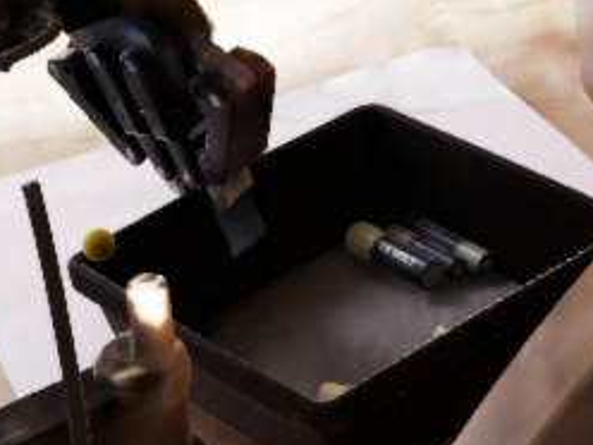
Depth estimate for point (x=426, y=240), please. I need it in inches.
42.0
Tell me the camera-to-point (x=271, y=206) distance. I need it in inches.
42.1
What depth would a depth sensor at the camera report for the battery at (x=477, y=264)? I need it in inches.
41.4
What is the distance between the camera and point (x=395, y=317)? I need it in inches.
40.9
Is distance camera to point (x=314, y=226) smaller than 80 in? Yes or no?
yes
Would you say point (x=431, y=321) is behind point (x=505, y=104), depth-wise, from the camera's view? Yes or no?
no
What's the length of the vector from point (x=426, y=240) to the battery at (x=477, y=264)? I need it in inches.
1.1
